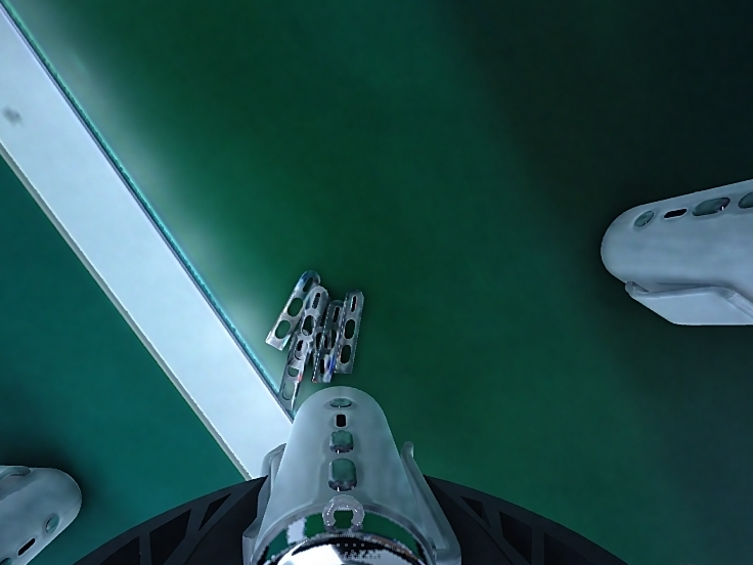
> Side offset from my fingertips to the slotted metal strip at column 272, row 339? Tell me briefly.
About 37 millimetres to the left.
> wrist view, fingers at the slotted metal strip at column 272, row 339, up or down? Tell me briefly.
Up, toward the slotted metal strip at column 272, row 339.
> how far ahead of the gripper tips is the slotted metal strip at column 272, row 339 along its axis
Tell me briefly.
Roughly 70 millimetres.
